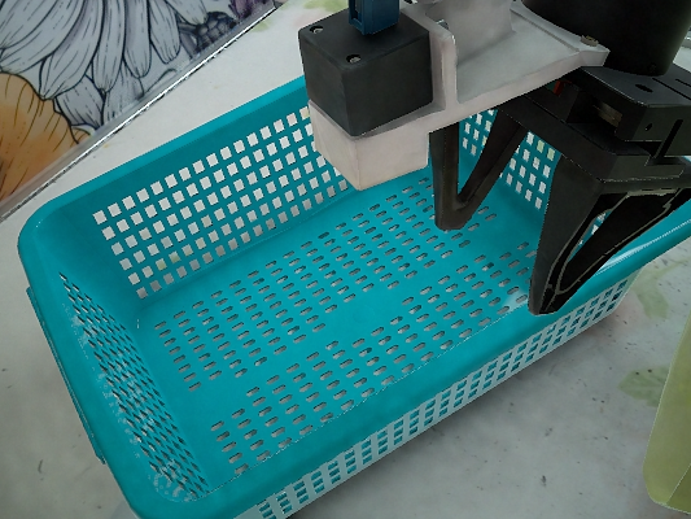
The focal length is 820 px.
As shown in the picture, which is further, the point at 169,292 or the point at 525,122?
the point at 169,292

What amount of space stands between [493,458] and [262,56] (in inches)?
18.33

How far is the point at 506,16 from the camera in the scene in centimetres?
26.6

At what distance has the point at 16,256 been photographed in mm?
654

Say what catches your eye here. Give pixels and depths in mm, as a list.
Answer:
- blue plastic basket (429,388): 393 mm

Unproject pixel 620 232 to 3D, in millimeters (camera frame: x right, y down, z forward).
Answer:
(104, -10, 314)

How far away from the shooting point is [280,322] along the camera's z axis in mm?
564

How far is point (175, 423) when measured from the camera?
0.508 metres

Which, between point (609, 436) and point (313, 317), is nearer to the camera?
point (609, 436)

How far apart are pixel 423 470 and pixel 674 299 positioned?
0.651ft

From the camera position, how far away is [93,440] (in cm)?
40.4

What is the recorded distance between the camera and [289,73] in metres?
0.759

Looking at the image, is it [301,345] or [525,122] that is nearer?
[525,122]

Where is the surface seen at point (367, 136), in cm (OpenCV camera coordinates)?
(0.7, -3.7, 24.8)

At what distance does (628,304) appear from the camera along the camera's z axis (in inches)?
21.01

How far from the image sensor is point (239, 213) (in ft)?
1.924

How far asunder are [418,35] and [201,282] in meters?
0.388

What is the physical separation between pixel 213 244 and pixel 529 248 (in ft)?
0.731
